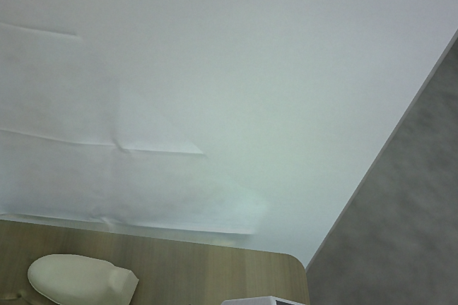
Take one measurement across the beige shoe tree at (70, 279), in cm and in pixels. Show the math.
True size ≈ 14.9 cm
Opposite edges: (29, 279), (139, 279)
Size in pixels = 139 - 29 = 110 px
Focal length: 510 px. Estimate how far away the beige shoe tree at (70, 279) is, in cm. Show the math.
Depth = focal length × true size / size in pixels = 510 × 14.9 / 110 = 69.1 cm
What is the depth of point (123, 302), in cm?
71.4
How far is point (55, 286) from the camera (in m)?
0.704
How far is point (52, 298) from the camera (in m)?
0.713
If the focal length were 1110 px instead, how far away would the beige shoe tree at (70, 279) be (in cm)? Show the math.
Depth = focal length × true size / size in pixels = 1110 × 14.9 / 110 = 150.4 cm
